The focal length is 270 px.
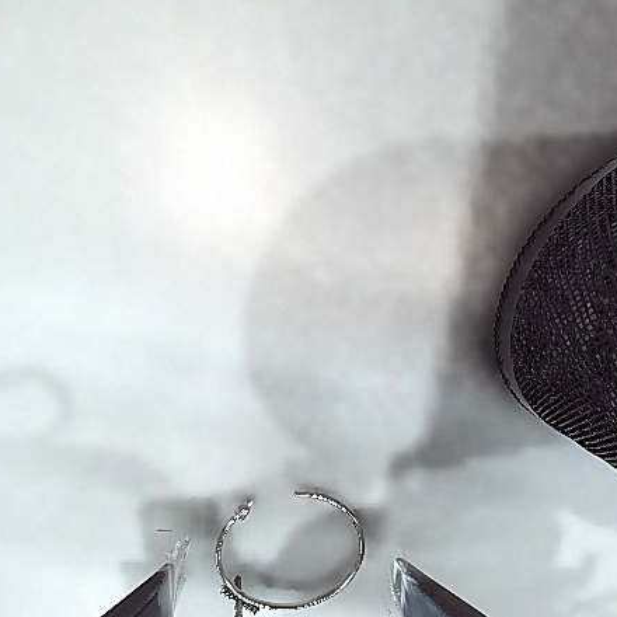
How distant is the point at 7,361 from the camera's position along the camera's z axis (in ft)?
0.219

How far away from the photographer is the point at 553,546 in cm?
9.4

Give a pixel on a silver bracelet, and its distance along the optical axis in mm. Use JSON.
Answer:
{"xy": [243, 598], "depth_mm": 77}

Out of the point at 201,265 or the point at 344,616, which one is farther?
the point at 344,616

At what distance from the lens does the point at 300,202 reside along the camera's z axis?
7.1 cm

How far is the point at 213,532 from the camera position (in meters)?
0.081

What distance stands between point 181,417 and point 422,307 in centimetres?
7.8

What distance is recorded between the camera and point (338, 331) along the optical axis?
0.249 ft

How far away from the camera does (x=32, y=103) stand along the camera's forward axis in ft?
0.203

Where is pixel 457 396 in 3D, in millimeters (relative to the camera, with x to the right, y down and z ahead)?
(43, 29, 82)

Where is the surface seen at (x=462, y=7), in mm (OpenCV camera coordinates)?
(29, -58, 70)

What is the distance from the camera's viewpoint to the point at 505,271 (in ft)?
0.257

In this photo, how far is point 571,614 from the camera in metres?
0.101

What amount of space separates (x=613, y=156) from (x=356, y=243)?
6.0cm

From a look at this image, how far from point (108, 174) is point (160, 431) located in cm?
7.3

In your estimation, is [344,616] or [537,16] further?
[344,616]

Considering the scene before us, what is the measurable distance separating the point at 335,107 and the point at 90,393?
0.101 metres
